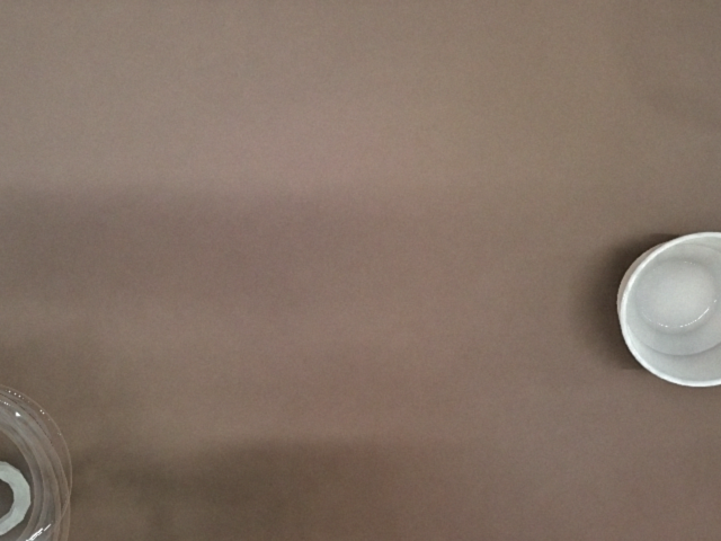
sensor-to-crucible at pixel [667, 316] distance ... 30 centimeters
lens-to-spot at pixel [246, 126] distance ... 29 centimeters
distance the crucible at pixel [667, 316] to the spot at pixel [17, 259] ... 20 centimeters
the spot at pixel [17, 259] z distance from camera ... 30 centimeters
